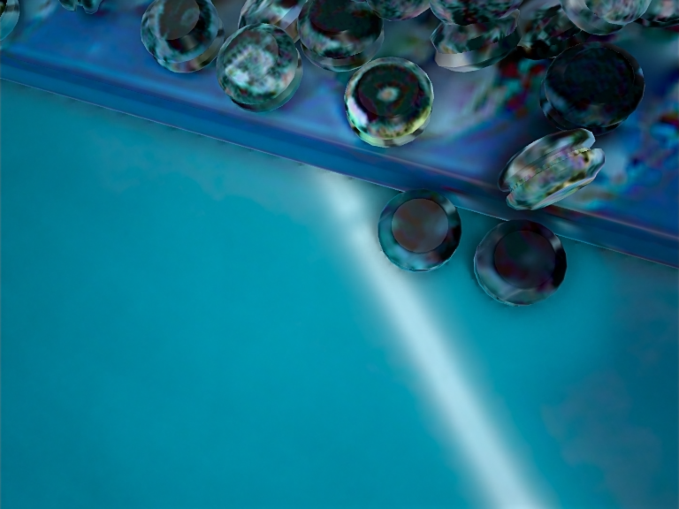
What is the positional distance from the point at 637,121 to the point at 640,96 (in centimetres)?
1.1

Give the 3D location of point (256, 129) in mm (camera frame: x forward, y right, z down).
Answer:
(132, -23, -35)

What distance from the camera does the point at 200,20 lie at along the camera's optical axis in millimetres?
127

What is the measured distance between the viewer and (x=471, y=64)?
11.6 centimetres

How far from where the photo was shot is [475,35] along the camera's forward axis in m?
0.11

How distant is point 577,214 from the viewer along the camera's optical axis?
0.378 ft

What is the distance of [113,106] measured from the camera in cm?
15.1

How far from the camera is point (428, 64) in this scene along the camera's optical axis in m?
0.13

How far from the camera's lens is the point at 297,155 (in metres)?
0.14

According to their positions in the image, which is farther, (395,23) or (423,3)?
(395,23)

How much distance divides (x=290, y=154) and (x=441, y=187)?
0.149 ft

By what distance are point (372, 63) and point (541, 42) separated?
4.3 cm

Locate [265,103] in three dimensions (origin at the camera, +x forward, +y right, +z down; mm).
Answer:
(124, -19, -40)

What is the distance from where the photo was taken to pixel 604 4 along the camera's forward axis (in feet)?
0.34
